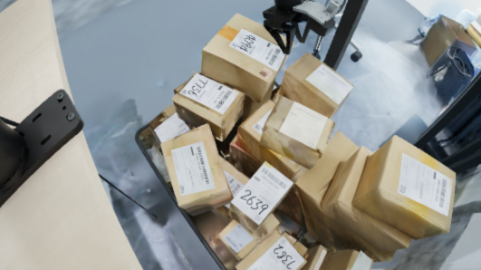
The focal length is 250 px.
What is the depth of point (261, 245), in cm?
55.3
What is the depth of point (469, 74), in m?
1.00
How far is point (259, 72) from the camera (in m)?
0.53
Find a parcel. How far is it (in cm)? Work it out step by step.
Location: (205, 106)
Endpoints: (180, 89), (238, 120)
Apparent size = √((238 - 180)² + (120 - 89)²) = 66 px
Actual size ≈ 16.5 cm
Depth = focal length × actual size / apparent size = 250 × 16.5 / 66 = 62.5 cm
